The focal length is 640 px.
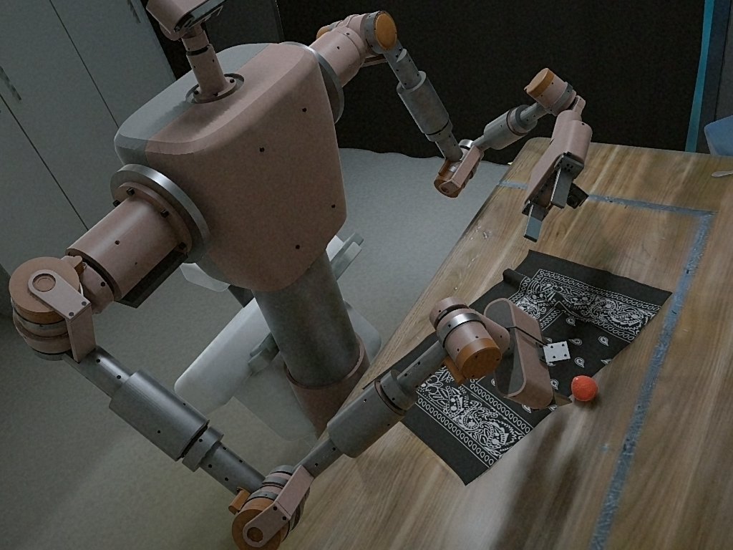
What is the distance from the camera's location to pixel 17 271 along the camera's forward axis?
744 mm

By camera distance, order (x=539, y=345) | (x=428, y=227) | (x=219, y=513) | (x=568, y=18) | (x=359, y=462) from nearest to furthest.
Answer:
(x=539, y=345) → (x=359, y=462) → (x=219, y=513) → (x=568, y=18) → (x=428, y=227)

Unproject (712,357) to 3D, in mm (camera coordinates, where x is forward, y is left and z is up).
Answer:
(1081, -582, -139)

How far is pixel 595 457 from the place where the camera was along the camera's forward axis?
996 mm

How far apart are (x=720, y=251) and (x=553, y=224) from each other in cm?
32.9

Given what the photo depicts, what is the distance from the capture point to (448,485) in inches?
40.05

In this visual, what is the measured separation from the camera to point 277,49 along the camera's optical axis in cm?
102.0

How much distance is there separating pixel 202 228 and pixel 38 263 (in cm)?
21.1

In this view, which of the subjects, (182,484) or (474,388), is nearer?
(474,388)

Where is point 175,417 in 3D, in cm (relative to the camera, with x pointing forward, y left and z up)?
(81.5, 24.2, -18.0)

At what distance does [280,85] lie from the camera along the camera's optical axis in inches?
36.68

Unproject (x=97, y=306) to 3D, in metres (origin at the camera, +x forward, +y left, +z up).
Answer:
(0.822, 0.344, -0.040)

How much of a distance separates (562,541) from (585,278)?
1.769 feet

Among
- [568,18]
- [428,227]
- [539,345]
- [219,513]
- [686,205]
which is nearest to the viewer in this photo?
[539,345]

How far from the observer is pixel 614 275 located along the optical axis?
125.9 centimetres

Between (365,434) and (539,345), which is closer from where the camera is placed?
(365,434)

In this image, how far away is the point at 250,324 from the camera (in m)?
1.398

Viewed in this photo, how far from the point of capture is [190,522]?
6.793ft

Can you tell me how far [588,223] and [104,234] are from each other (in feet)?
3.273

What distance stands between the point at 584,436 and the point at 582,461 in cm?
4.6

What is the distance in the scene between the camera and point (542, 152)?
5.337 feet

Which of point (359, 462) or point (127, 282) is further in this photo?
point (359, 462)

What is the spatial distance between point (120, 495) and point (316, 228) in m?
1.604
